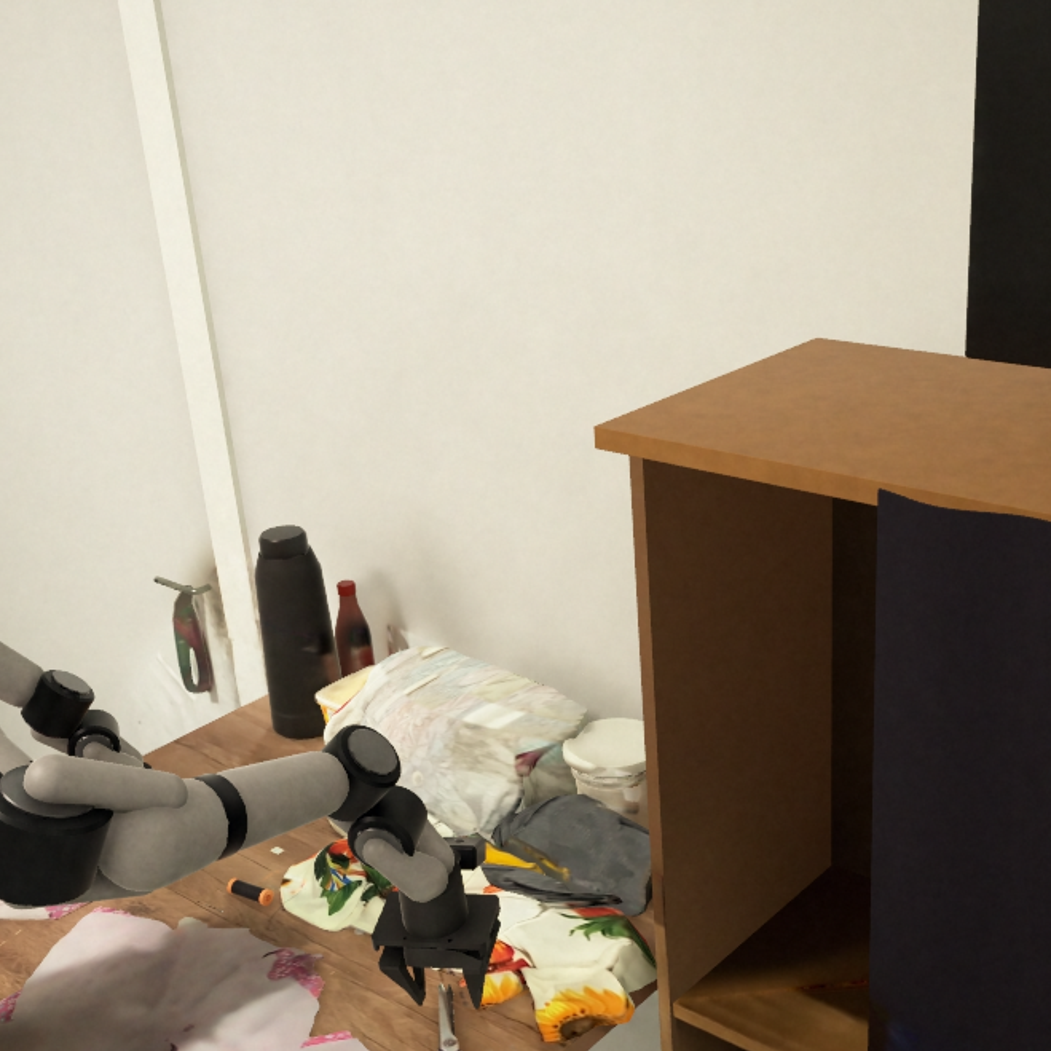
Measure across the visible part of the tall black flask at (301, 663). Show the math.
Real span ≈ 26.8 cm
Edge pixels: (289, 558), (311, 738)
Span in pixels = √((311 − 289)² + (738 − 558)²) = 181 px
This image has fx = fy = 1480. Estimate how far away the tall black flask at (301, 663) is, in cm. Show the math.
Distance from the camera = focal length × real span / span in pixels = 1480 × 26.8 / 181 = 219.1 cm
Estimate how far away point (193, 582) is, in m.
2.546
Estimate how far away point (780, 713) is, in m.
1.548
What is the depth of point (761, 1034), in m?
1.450
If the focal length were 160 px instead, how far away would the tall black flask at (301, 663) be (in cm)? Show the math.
Distance from the camera = focal length × real span / span in pixels = 160 × 26.8 / 181 = 23.7 cm
